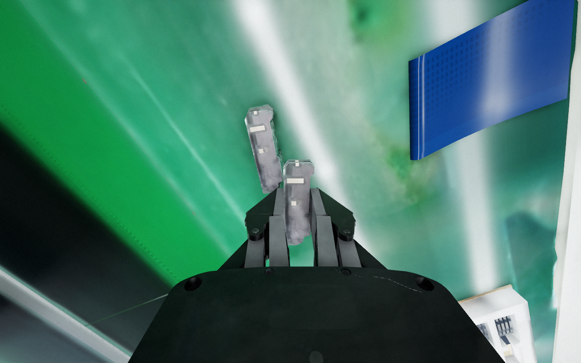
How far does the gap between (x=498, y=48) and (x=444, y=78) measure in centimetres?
4.6

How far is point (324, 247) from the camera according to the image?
90 mm

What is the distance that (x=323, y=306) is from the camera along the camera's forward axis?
52 millimetres

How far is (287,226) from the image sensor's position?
0.152m

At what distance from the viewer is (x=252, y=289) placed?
56 mm

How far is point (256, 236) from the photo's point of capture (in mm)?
99

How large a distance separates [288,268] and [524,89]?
0.258 metres

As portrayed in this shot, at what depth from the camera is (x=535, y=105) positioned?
17.7 centimetres

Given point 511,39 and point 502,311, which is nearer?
point 511,39

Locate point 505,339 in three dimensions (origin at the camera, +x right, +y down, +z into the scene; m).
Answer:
(0.335, 0.246, 0.308)

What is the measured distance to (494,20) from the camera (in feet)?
0.508

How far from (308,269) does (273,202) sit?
0.070m

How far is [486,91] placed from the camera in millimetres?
176

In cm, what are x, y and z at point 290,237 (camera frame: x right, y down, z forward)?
(0.0, 4.5, 15.7)

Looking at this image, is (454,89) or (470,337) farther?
(454,89)

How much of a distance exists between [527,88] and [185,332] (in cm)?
28.9

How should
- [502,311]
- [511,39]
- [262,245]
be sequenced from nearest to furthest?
1. [262,245]
2. [511,39]
3. [502,311]
